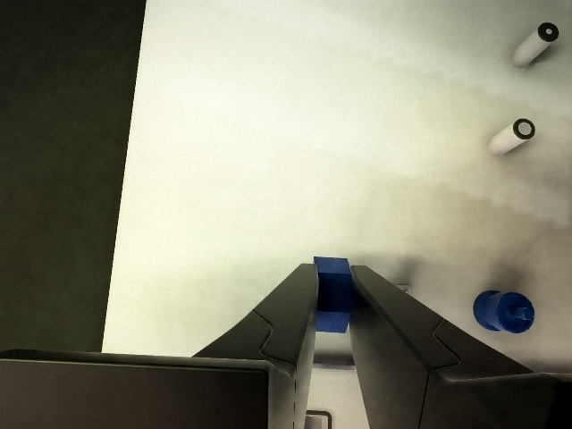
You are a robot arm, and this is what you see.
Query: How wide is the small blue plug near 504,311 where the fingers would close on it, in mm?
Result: 13 mm
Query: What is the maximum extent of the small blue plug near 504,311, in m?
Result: 0.022 m
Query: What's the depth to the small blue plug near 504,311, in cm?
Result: 13.6 cm
